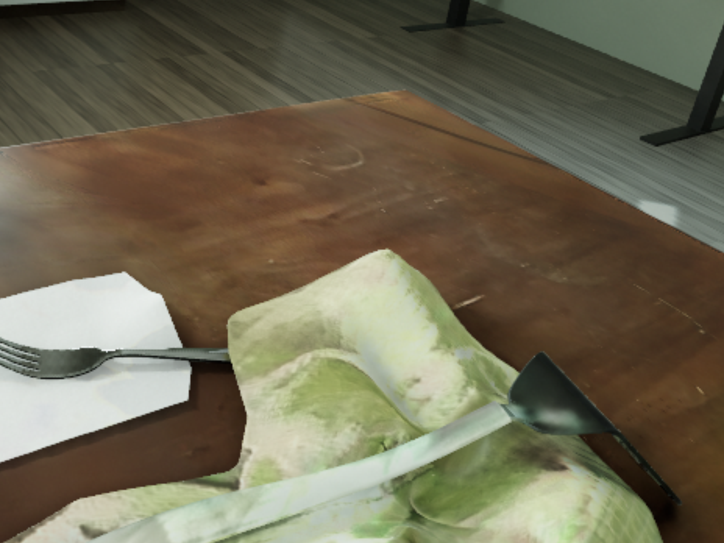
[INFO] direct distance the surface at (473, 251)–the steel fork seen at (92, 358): 0.32 metres.
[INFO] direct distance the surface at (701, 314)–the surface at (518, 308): 0.15 metres.
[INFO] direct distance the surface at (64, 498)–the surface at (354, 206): 0.38 metres.
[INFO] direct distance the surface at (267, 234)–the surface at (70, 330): 0.19 metres.
